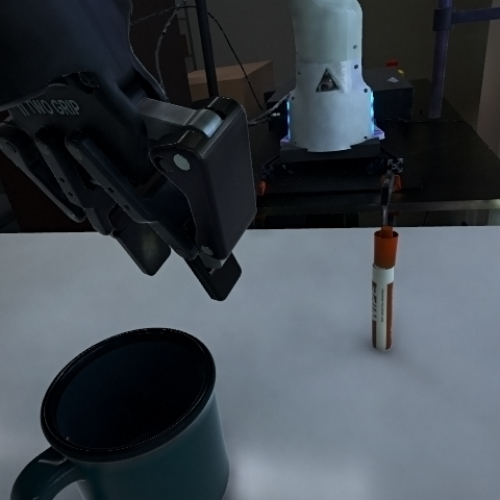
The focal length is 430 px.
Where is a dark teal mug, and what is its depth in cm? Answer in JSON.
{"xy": [108, 408], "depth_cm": 31.0}
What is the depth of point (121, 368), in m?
0.308
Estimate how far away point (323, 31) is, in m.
0.672
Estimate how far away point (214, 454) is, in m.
0.263
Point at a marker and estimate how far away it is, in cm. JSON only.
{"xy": [380, 336], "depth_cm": 37.8}
